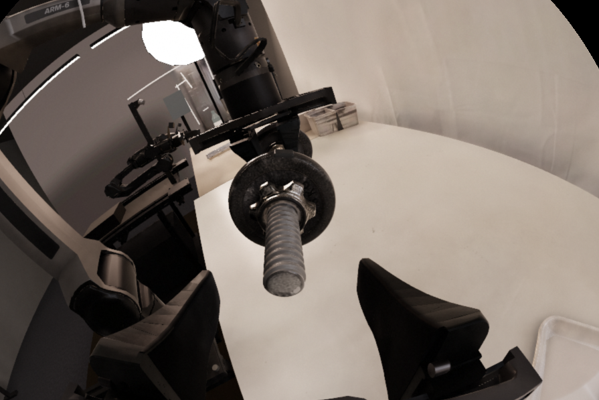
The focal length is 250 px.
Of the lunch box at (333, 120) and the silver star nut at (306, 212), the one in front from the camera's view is the silver star nut.
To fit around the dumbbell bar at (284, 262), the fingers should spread 1 inch.
